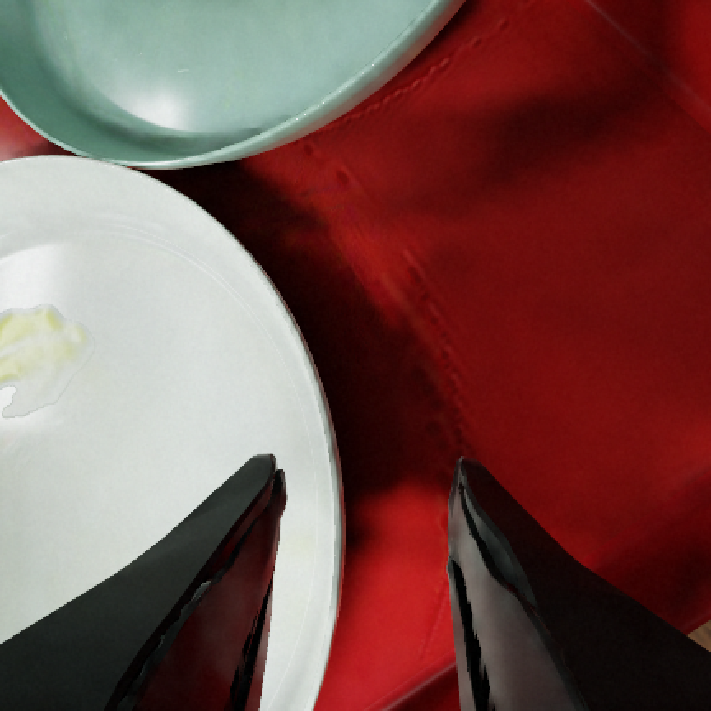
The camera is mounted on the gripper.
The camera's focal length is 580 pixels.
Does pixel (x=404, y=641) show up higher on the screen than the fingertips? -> No.
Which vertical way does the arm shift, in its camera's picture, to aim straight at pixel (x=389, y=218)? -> Up.
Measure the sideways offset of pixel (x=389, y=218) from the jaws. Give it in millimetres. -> Right: 3 mm.
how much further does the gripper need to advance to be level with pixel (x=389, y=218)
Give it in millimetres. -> 68 mm.
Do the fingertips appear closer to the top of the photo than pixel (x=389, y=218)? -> No.
